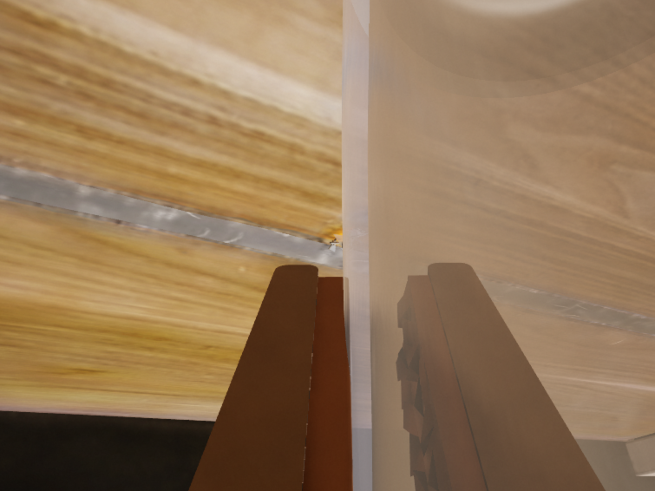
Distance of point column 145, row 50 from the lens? Close to 17.4 cm.
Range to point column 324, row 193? I'd say 24.5 cm.
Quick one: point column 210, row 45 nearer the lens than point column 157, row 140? Yes
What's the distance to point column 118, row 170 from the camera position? Roughly 21.7 cm from the viewpoint.
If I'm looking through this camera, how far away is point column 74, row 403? Roughly 42.3 cm from the viewpoint.
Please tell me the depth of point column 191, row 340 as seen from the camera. Somewhere near 35.4 cm.
